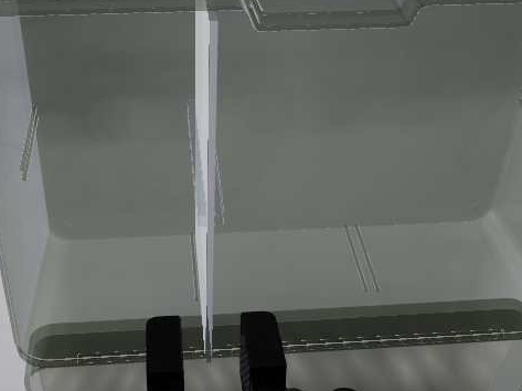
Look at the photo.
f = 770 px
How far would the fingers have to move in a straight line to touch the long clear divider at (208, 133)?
5.1 cm in a straight line.
